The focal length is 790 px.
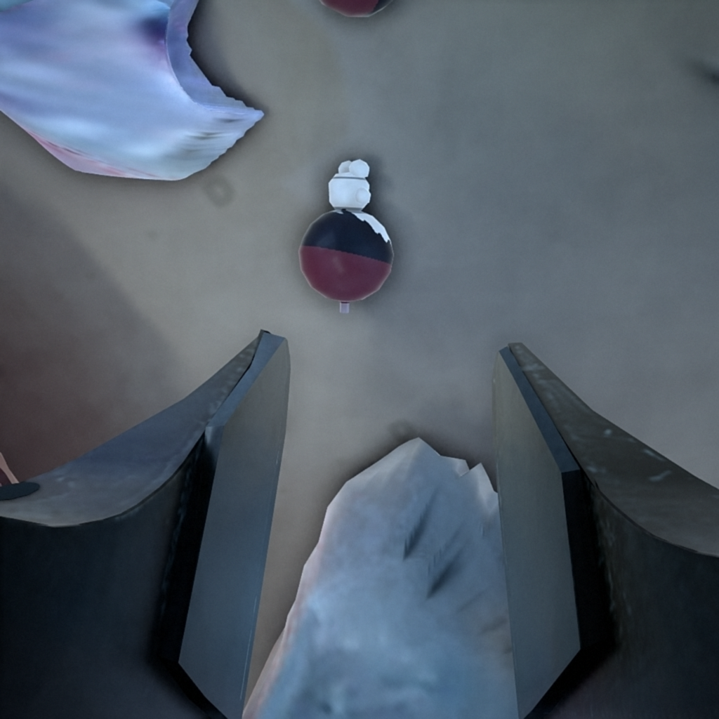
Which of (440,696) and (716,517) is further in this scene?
(440,696)

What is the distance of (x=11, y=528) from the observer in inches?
1.97

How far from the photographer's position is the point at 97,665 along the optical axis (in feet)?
0.219

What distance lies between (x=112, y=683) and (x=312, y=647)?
0.121 m

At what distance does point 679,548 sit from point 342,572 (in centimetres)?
12.9

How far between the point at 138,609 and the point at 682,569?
0.164 ft

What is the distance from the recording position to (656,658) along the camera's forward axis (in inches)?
2.68

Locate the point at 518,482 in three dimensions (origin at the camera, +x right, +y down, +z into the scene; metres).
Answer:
(0.025, 0.019, 0.122)

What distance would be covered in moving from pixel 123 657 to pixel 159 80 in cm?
11.4

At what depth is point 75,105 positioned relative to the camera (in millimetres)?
149

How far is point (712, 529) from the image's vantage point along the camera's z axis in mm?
71

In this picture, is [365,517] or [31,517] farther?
[365,517]

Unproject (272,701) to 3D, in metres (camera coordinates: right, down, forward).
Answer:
(-0.022, 0.085, 0.195)

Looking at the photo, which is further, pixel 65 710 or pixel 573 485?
pixel 573 485

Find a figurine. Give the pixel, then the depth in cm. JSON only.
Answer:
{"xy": [333, 262], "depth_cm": 16.5}

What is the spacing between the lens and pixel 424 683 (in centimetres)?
17.0

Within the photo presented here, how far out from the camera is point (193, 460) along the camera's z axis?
9.5cm

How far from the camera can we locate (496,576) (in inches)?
6.87
